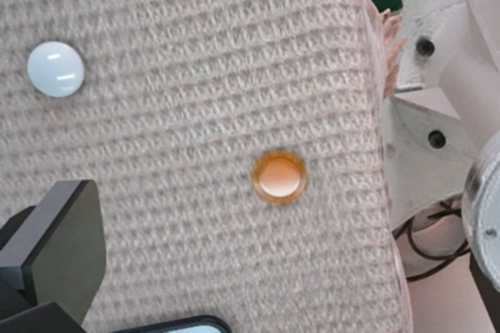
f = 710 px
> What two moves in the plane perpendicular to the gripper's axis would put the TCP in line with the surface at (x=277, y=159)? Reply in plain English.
In the end effector's frame, pointing the fingers straight at the surface at (x=277, y=159) calls for a shift of 11 mm left and 74 mm down.
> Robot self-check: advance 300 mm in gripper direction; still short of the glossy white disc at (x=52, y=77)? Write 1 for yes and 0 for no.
0
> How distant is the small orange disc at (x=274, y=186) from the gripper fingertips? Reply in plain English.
The small orange disc at (x=274, y=186) sits 230 mm from the gripper's fingertips.
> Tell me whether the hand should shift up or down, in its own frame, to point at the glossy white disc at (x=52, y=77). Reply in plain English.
For pointing at the glossy white disc at (x=52, y=77), the required vertical shift in the gripper frame is down.
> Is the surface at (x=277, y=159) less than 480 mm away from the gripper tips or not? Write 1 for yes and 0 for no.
1
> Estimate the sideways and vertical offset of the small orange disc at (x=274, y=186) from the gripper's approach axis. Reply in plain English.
In the gripper's frame, pointing the fingers straight at the small orange disc at (x=274, y=186) calls for a shift of 13 mm left and 89 mm down.
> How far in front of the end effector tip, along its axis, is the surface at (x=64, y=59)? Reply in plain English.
Looking down the gripper's axis, the fingertips are behind the surface at (x=64, y=59) by 214 mm.
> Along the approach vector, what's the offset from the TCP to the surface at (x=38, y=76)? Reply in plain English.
The approach-axis offset between the TCP and the surface at (x=38, y=76) is 214 mm.
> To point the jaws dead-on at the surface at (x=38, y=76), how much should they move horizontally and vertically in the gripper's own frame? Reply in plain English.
The in-plane displacement from the gripper axis to the surface at (x=38, y=76) amounts to 133 mm left and 28 mm down.
